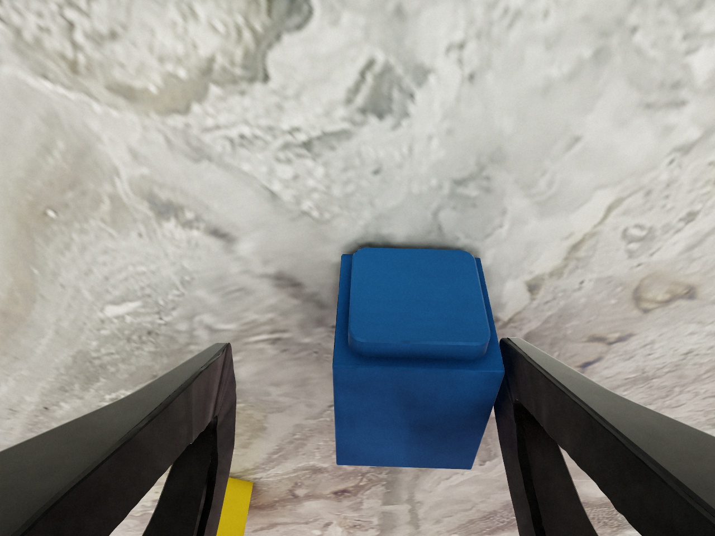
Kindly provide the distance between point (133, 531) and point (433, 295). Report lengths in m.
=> 0.221 m
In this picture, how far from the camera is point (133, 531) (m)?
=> 0.243 m
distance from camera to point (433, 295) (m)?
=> 0.102 m
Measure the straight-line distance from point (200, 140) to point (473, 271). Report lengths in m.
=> 0.061 m
